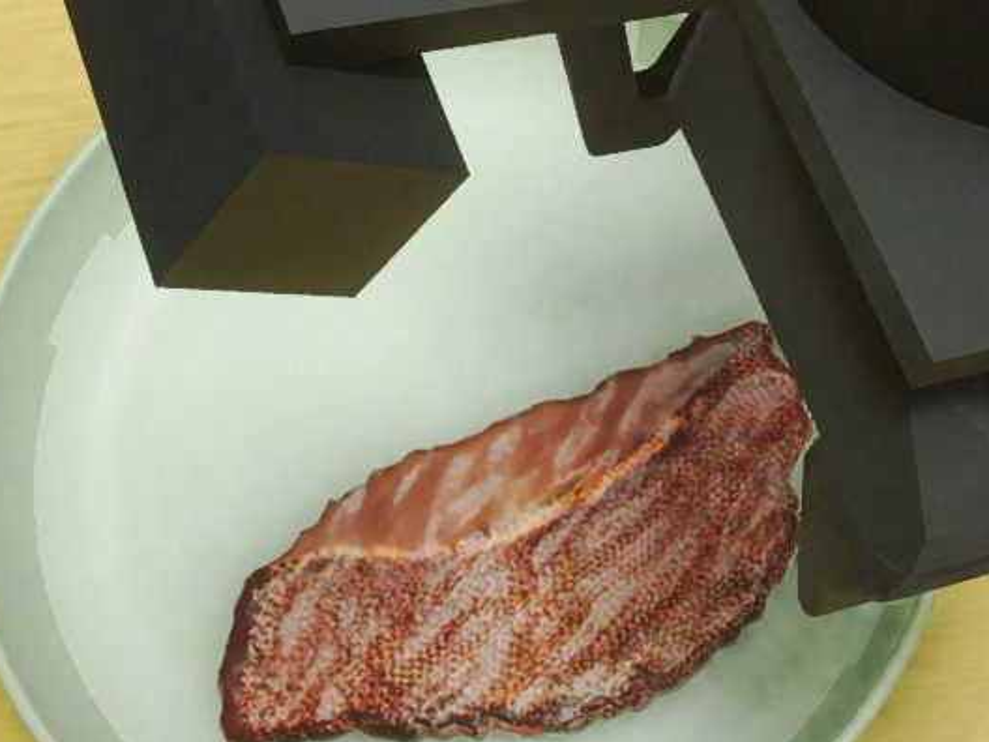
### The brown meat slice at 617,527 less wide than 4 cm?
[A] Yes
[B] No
[B]

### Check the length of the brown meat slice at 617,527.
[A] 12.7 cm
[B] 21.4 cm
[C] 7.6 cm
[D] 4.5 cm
[A]

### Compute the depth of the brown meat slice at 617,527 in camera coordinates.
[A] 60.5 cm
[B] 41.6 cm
[B]

